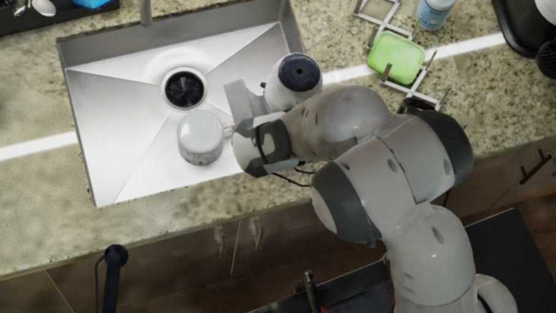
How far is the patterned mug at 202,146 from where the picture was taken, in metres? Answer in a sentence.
Along the camera's viewing axis, the patterned mug at 202,146 is 2.1 m out.

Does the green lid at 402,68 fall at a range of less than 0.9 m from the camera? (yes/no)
No

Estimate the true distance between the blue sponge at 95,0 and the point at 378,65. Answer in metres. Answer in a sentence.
The direct distance between the blue sponge at 95,0 and the point at 378,65 works out to 0.6 m.

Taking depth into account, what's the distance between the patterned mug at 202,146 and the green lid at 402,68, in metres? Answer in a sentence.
The vector from the patterned mug at 202,146 to the green lid at 402,68 has a length of 0.5 m.

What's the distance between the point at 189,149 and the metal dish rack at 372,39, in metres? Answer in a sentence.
The vector from the point at 189,149 to the metal dish rack at 372,39 has a length of 0.5 m.

